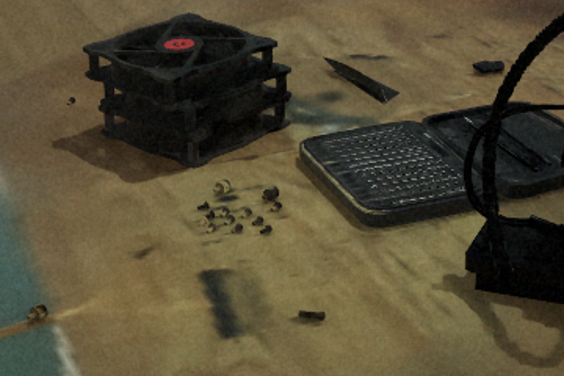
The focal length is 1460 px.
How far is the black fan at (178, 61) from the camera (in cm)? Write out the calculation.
True span ≈ 13.6 cm
Endpoints: (107, 84), (260, 36)
Span in pixels = √((260 − 107)² + (84 − 36)²) = 160 px
Depth = focal length × true span / span in pixels = 1460 × 13.6 / 160 = 124.1 cm
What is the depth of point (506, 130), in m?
1.20
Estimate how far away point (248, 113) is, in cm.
122.7
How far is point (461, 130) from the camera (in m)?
1.22
